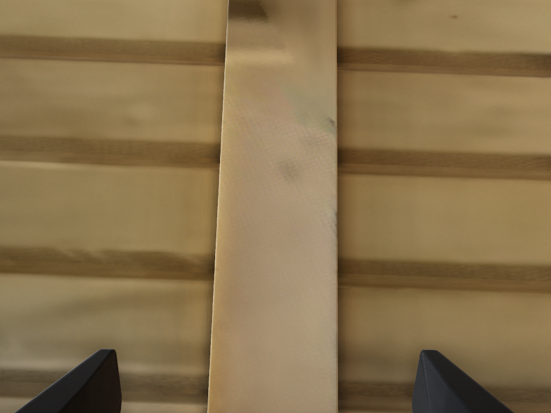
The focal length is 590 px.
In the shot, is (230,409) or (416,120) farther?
(416,120)

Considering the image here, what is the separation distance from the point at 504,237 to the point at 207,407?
86mm

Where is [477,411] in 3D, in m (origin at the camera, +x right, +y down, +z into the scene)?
(0.028, 0.029, 0.082)

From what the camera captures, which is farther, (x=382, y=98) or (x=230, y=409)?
(x=382, y=98)

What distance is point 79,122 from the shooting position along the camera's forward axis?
16.1 cm

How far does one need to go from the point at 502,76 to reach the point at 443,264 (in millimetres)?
57

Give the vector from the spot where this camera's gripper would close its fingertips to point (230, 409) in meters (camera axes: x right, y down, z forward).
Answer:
(-0.009, 0.014, 0.023)

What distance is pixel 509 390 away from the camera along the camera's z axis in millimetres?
144

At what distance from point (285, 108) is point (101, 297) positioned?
0.221ft

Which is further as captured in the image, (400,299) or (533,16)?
(533,16)

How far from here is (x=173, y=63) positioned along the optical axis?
0.546ft

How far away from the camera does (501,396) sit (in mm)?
145

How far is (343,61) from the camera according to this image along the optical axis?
168 millimetres

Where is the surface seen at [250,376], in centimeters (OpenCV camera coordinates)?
(-0.6, 4.0, 13.7)

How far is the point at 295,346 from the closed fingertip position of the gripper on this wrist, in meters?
0.027

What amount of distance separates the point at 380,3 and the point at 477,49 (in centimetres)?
3.1

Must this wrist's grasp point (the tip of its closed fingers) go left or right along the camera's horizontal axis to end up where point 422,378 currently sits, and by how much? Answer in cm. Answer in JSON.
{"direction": "right", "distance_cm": 2.8}

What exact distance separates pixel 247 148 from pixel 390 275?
0.050 m

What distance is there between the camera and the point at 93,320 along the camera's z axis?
14.8 cm

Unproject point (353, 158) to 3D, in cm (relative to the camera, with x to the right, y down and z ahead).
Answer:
(2.1, -1.3, 16.0)

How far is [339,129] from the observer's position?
161mm

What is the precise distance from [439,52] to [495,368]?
0.086m

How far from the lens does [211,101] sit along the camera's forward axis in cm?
16.2

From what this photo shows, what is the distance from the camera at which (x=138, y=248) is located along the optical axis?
15.2 cm
